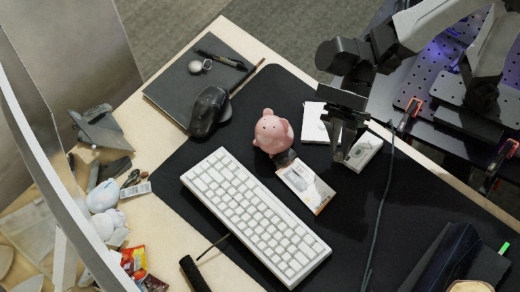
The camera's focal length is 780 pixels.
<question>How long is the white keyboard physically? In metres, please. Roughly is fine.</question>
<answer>approx. 0.3 metres</answer>
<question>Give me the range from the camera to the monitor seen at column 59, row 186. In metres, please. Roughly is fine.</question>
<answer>approx. 1.1 metres</answer>
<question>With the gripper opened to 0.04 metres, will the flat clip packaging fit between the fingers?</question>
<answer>no</answer>
